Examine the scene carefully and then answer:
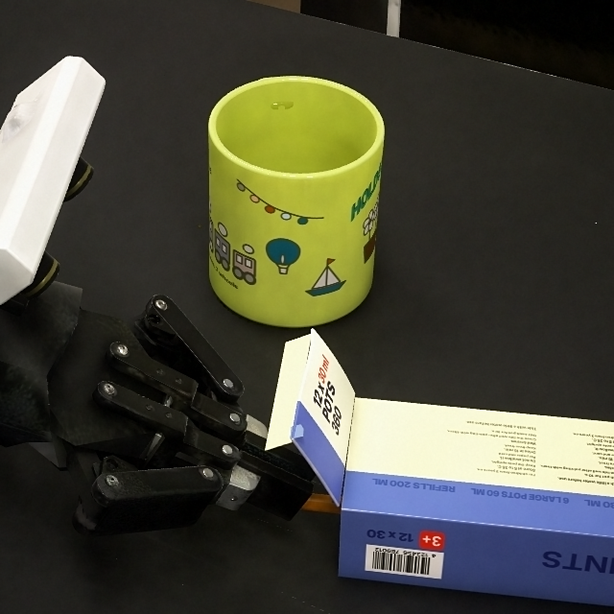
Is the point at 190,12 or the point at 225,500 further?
the point at 190,12

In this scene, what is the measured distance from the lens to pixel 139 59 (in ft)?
3.945

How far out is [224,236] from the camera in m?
1.002

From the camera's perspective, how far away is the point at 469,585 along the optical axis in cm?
88.7

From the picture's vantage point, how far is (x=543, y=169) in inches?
44.57

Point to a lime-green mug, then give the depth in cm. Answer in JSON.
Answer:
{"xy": [308, 244], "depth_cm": 98.5}

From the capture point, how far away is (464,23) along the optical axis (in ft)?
6.139

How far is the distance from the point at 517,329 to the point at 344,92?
0.482 feet

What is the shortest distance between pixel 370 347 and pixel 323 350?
0.384 ft

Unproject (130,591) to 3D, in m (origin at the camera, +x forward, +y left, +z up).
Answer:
(0.884, 0.076, -0.123)

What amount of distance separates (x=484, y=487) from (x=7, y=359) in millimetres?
212

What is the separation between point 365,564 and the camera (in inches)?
34.91

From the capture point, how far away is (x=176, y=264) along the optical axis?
1057 millimetres

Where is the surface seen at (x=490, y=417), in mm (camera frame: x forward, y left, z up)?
(913, -82, -49)

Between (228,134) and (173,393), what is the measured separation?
19.2 centimetres

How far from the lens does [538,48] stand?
183.2cm

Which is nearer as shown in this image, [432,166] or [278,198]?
[278,198]
